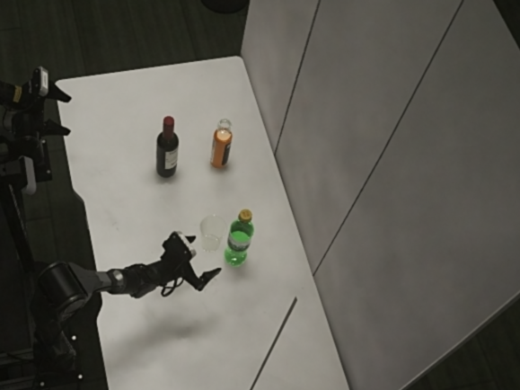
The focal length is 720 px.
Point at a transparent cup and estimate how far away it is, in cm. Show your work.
Pixel: (212, 240)
Edge pixels: (213, 214), (213, 251)
Apparent size = 251 − 214 = 37 px
True size ≈ 10.3 cm
Distance = focal length × true size / apparent size = 720 × 10.3 / 37 = 200.4 cm
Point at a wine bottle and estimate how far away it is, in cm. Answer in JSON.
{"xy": [166, 170], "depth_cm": 205.3}
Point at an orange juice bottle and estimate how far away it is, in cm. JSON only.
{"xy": [222, 145], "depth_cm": 200.8}
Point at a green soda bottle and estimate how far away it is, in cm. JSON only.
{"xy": [234, 252], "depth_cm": 190.4}
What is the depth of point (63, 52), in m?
3.238
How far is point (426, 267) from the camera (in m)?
1.343
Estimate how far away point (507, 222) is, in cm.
106.7
